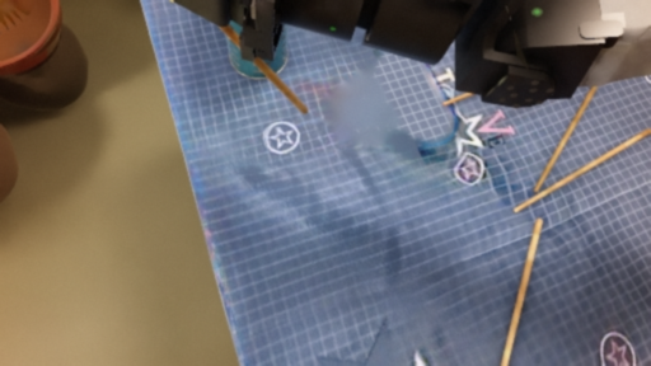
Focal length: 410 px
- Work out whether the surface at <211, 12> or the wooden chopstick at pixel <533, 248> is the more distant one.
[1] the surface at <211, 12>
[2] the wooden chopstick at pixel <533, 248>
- 2
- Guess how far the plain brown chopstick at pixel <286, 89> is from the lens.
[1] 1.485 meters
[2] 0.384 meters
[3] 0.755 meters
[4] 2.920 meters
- 2
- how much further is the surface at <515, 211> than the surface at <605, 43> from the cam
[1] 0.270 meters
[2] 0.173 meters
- 1
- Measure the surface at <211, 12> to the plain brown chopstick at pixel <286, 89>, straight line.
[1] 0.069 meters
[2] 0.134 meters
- 2
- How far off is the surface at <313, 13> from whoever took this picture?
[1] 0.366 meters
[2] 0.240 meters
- 2
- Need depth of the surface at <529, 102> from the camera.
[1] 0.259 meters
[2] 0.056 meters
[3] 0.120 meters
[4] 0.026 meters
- 1
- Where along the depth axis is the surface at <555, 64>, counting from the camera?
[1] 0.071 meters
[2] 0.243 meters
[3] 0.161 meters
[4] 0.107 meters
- 2
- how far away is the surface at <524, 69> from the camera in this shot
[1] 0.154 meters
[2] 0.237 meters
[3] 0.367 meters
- 2
